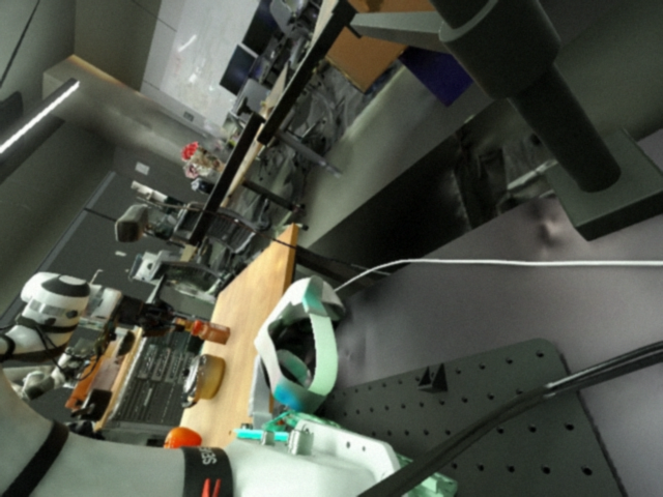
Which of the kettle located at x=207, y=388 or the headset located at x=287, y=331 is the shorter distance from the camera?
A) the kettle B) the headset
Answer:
B) the headset
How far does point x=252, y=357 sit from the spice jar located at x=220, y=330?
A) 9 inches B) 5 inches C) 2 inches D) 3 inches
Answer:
A) 9 inches
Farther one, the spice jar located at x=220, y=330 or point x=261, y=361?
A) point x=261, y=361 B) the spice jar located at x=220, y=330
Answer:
B) the spice jar located at x=220, y=330
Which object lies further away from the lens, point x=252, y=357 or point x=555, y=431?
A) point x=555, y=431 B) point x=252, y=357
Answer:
B) point x=252, y=357
